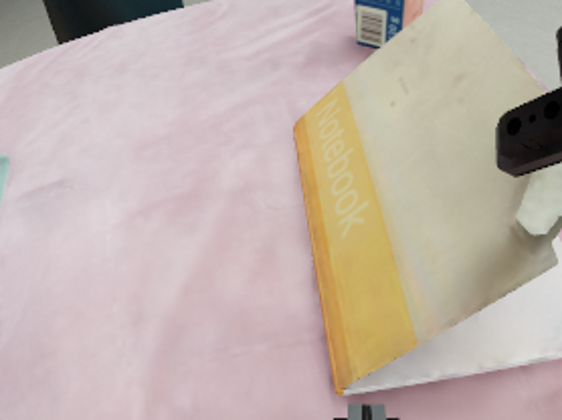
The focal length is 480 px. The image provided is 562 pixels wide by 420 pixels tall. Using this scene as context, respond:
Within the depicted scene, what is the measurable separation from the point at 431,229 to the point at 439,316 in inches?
1.70

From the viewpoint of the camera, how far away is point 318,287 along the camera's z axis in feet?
0.844

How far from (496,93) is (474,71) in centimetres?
2.6

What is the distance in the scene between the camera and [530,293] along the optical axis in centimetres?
23.6

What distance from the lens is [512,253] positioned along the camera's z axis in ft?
0.568

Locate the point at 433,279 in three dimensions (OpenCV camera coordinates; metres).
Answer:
(0.065, 0.029, 0.198)

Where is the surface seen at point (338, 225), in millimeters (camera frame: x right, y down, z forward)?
(32, 8, 266)

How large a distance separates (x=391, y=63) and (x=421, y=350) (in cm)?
18.3

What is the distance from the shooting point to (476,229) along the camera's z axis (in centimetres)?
19.2

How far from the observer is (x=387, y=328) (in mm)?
206

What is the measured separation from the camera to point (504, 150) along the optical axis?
0.147m

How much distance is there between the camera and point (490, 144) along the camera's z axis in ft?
0.680

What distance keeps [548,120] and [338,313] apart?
142 millimetres

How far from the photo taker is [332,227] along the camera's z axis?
269 mm
